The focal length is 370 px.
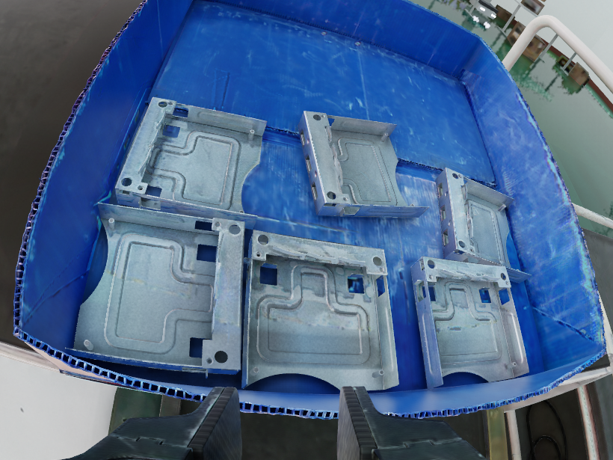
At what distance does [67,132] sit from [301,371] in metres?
0.223

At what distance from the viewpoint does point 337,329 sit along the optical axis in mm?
280

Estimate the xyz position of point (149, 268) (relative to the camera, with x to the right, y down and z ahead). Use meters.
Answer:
(-0.114, 0.029, 0.256)

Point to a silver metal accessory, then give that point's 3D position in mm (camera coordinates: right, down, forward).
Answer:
[461,319], at (145, 84, 324)

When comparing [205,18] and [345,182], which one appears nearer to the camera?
[345,182]

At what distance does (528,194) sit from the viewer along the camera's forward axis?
1.339 ft

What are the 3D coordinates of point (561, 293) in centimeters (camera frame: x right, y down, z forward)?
(27.4, 7.1, 33.5)

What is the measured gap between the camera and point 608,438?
1.891ft

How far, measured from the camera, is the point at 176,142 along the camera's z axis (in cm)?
32.2

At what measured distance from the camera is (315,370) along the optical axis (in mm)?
258

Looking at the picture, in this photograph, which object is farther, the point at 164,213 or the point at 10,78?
the point at 10,78

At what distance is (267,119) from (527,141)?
1.094ft

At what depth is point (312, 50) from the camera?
1.487 ft

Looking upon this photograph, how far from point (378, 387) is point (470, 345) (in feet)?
0.351

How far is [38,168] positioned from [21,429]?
0.333 meters

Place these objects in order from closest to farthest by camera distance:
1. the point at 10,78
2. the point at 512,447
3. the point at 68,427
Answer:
the point at 10,78 → the point at 68,427 → the point at 512,447

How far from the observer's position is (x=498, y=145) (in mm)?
465

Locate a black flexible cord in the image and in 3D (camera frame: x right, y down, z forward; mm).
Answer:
(531, 451), at (715, 710, 896)

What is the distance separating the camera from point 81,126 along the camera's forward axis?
0.690ft
